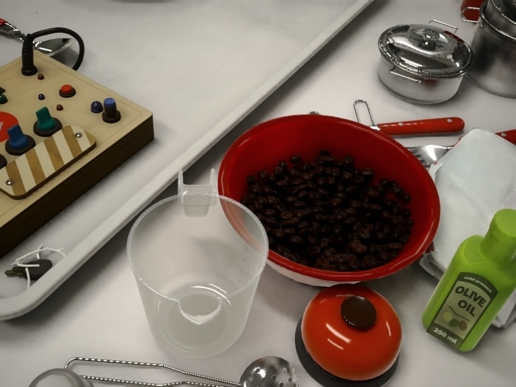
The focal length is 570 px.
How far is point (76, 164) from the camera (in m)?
0.440
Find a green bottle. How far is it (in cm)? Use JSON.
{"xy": [455, 307], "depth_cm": 36.7}
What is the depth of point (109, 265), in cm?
42.1
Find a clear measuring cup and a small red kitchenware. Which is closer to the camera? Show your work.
Clear measuring cup: at (204, 313), depth: about 39.8 cm
Small red kitchenware: at (360, 335), depth: about 35.4 cm
Depths: 35.4 < 39.8
Closer to the camera: small red kitchenware
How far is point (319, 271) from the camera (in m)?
0.364
